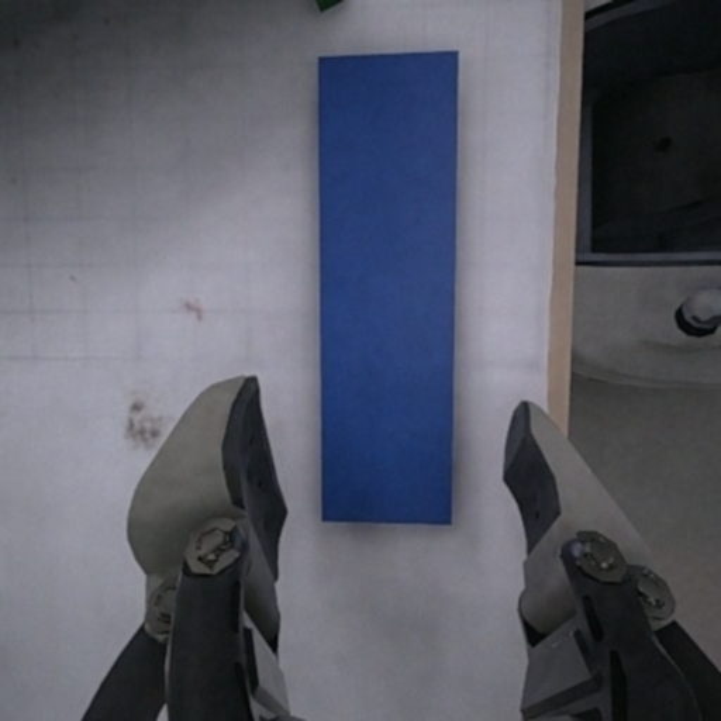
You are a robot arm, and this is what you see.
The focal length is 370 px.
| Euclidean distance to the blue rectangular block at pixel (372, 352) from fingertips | 2.7 centimeters |
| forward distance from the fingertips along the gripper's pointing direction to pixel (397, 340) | 2.9 centimeters |
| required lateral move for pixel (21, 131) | left |
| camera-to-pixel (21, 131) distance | 15.4 centimeters |
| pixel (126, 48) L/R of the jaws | left |
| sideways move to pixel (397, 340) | 0.4 centimeters to the right |
